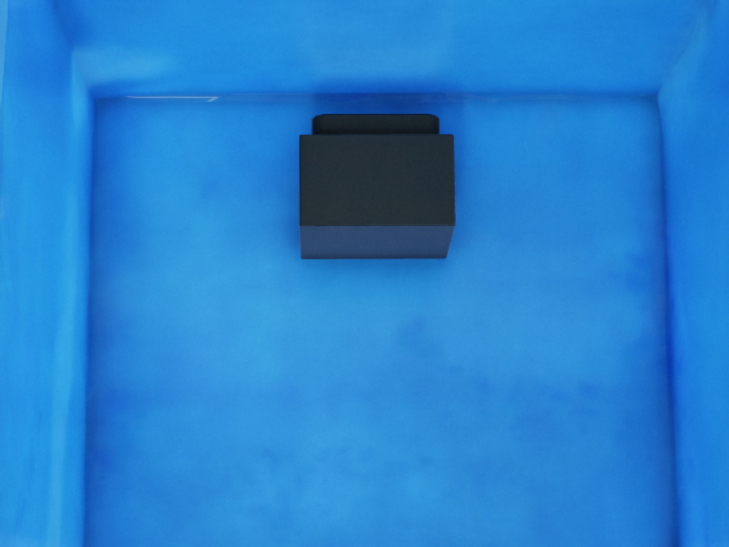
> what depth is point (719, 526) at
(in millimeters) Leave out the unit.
403
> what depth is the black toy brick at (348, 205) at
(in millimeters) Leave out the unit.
427
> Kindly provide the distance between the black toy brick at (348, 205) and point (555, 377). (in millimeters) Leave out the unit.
62
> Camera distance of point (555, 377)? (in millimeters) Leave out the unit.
452
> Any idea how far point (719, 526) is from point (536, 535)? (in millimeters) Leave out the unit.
53
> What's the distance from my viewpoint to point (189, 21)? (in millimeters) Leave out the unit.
418
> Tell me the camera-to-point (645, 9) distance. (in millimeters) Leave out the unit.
414
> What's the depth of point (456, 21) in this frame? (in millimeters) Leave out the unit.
419
